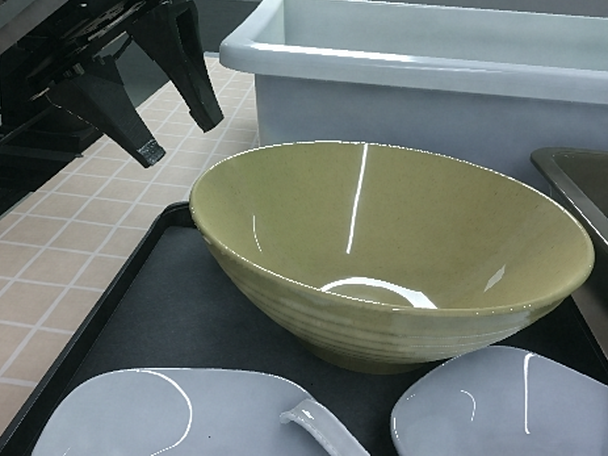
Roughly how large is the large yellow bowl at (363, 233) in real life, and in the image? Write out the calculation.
Physical size ≈ 19.0 cm
Opposite edges: (215, 258), (594, 258)
Size in pixels = 594 - 215 = 379 px
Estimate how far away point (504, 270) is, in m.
0.378
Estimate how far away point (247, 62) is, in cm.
47.1
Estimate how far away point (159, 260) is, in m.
0.454
